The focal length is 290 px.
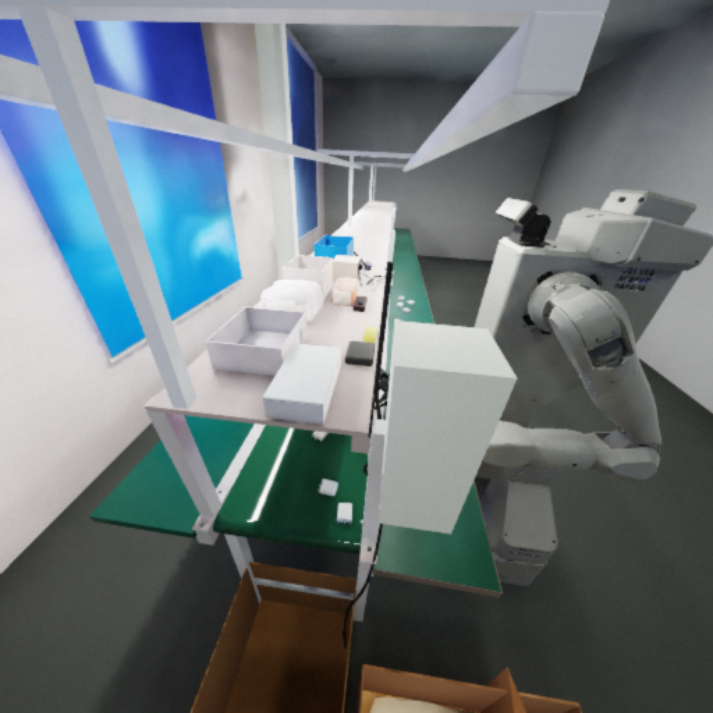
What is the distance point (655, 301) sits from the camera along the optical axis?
734 mm

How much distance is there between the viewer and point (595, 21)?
0.783ft

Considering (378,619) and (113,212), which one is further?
(378,619)

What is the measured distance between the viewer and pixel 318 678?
3.427 feet

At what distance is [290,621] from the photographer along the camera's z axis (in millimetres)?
1173

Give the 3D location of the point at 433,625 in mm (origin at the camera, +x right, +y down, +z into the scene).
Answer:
(318, 1107, 1186)

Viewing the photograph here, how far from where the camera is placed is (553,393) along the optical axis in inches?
35.90

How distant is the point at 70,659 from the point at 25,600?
35.9cm

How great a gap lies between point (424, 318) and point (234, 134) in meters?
1.413

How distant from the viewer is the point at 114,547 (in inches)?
54.04

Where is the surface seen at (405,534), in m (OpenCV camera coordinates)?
(0.133, 0.479, 0.778)

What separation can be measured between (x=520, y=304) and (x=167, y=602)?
1.756 m

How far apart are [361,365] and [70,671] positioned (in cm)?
155.5

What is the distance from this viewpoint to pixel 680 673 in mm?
1102

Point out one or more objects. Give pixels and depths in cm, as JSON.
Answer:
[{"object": "dark grey case", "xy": [358, 355], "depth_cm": 70.2}, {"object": "peach packet", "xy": [350, 288], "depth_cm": 98.9}, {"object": "white storage box", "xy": [305, 415], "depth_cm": 52.8}, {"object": "grey tray", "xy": [252, 327], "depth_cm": 82.1}]

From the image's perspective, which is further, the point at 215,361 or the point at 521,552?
the point at 521,552

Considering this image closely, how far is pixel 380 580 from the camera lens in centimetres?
131.3
